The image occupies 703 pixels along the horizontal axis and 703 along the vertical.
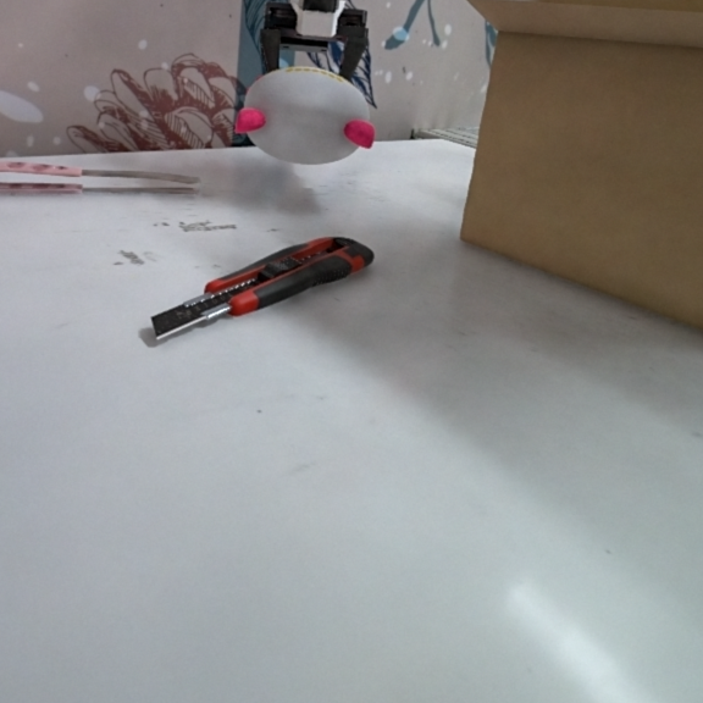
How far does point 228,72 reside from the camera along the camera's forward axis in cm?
86.2

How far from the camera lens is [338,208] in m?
0.638

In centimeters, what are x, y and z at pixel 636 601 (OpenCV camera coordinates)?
(9.0, 7.9, 25.4)

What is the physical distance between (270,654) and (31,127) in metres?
0.741

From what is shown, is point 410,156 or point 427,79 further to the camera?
point 427,79

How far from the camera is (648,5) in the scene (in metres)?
0.396

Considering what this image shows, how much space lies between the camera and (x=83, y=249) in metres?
0.479

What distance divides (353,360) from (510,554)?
14.2 centimetres

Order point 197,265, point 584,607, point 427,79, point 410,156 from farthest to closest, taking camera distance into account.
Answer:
point 427,79 → point 410,156 → point 197,265 → point 584,607

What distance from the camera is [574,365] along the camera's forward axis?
0.404m

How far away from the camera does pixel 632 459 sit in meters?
0.329

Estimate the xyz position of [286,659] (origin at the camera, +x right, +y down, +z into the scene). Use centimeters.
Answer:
(-2.0, 8.7, 21.1)

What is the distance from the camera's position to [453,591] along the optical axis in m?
0.245

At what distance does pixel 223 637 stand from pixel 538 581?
0.351 ft

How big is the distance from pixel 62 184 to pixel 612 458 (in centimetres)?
50.1

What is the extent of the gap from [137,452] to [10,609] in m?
0.085

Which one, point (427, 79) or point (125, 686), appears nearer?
point (125, 686)

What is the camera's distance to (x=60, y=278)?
1.407 ft

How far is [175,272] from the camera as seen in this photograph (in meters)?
0.459

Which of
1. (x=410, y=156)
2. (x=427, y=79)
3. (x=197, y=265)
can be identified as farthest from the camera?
(x=427, y=79)

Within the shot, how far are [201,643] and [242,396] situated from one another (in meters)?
0.138

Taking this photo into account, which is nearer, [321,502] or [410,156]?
[321,502]

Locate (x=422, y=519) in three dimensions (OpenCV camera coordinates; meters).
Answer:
(0.024, 0.060, 0.274)
